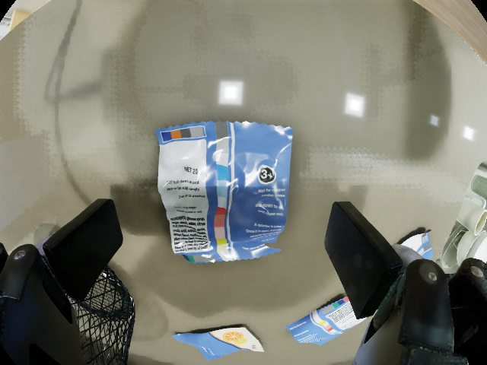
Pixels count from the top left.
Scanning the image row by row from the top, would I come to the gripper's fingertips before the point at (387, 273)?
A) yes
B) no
A) yes

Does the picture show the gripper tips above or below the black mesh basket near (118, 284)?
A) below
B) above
B) above

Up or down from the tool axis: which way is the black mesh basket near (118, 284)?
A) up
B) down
B) down

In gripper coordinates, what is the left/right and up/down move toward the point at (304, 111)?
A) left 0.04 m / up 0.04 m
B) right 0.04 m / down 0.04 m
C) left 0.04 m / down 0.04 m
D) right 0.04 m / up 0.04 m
D) right 0.04 m / up 0.04 m

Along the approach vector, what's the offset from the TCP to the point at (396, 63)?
0.02 m

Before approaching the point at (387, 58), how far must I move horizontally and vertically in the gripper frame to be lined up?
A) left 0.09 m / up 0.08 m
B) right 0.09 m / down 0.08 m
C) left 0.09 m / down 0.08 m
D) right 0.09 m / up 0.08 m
D) right 0.09 m / up 0.08 m

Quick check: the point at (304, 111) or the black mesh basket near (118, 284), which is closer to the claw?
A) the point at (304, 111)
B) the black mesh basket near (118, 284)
A) the point at (304, 111)

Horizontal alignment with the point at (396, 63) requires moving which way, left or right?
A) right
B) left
A) right

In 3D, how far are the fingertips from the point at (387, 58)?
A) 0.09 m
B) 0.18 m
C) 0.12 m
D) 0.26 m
C) 0.12 m

